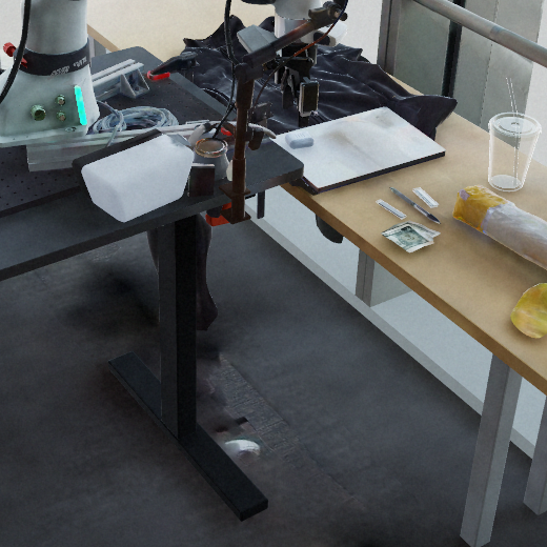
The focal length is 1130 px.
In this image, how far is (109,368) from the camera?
9.119ft

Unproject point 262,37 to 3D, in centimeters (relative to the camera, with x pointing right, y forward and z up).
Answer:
(-2.0, 205.7, 43.3)

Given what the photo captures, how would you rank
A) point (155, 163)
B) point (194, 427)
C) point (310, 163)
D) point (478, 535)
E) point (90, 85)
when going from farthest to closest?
point (194, 427) → point (478, 535) → point (310, 163) → point (90, 85) → point (155, 163)

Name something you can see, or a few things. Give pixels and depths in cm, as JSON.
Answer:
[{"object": "clear plastic cup", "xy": [505, 167], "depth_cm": 210.2}, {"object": "grey cable coil", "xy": [122, 115], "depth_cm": 201.4}]

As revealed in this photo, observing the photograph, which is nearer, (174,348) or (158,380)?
(174,348)

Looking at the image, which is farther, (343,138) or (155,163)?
(343,138)

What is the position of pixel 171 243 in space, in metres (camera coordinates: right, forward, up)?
(-0.204, 2.265, 0.060)

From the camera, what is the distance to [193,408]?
8.328 ft

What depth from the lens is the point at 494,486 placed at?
2314 mm

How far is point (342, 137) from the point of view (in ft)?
7.374

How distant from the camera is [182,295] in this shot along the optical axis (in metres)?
2.335

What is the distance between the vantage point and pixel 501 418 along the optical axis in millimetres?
2193

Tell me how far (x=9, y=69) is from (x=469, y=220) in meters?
0.840

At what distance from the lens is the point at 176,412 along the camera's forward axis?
2.523 meters

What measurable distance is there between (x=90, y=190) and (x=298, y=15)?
0.512 meters

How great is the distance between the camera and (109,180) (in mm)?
1763

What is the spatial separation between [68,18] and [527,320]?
34.56 inches
